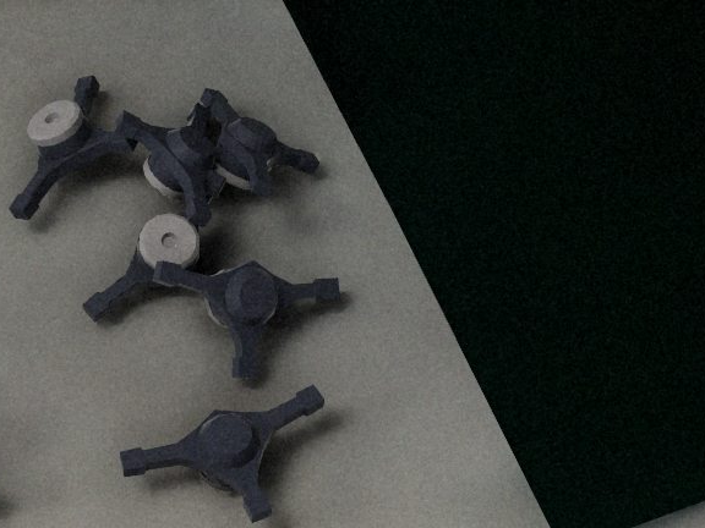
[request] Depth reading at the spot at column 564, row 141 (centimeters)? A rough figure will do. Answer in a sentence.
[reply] The range from the camera to the spot at column 564, row 141 is 37 centimetres.
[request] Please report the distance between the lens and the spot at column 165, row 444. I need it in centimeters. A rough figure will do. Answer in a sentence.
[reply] Relative to the camera, the spot at column 165, row 444 sits at a depth of 32 centimetres.
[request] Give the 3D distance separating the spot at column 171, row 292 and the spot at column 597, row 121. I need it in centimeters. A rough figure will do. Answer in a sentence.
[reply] A string stretched from the spot at column 171, row 292 to the spot at column 597, row 121 would measure 10 centimetres.
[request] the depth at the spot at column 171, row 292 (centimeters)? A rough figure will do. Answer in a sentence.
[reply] In this image, the depth of the spot at column 171, row 292 is roughly 34 centimetres.
